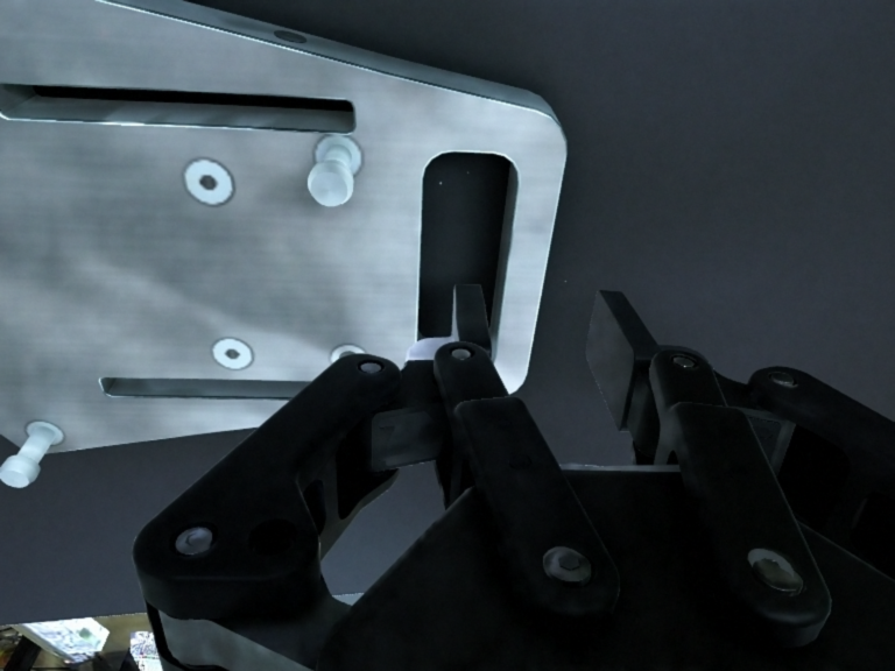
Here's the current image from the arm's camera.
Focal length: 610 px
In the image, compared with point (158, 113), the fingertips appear lower.
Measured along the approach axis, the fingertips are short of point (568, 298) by 70 millimeters.
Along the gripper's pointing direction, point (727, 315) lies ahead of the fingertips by 72 millimeters.
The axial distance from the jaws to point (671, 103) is 59 millimeters.
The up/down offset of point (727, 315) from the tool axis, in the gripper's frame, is 35 millimeters down.
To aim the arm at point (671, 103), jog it 51 millimeters to the right and 50 millimeters up.
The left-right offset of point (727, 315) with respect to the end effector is 94 millimeters to the right.
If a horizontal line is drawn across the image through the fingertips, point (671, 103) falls above it.
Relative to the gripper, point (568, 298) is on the right.
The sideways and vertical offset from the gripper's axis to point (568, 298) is 26 millimeters to the right and 26 millimeters down.
